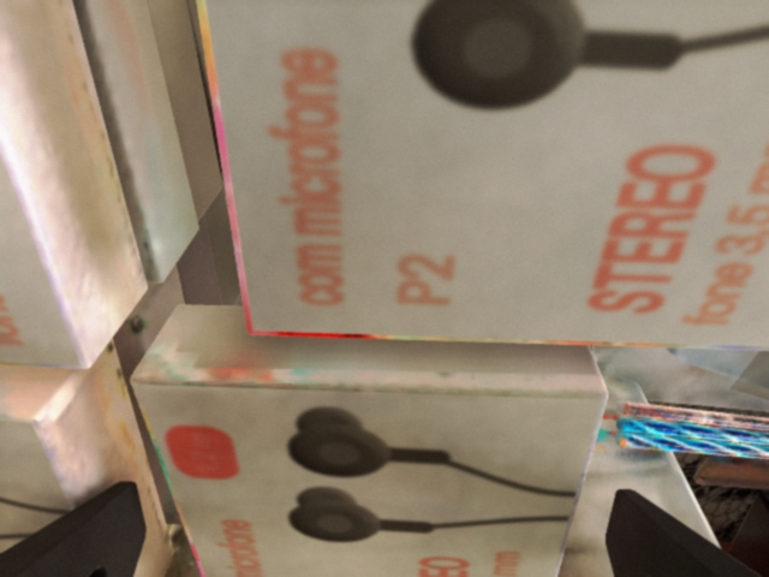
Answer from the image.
- How far apart sideways are the gripper tips and the spot at pixel (673, 505), and in what direction?
- 8.2 cm to the right
- Q: fingertip offset to the spot at pixel (150, 34) in gripper frame?
- 4.1 cm to the left, 8.5 cm up, 2.8 cm forward
- How far from the tips of my gripper is the spot at pixel (653, 495)?
- 9.3 cm
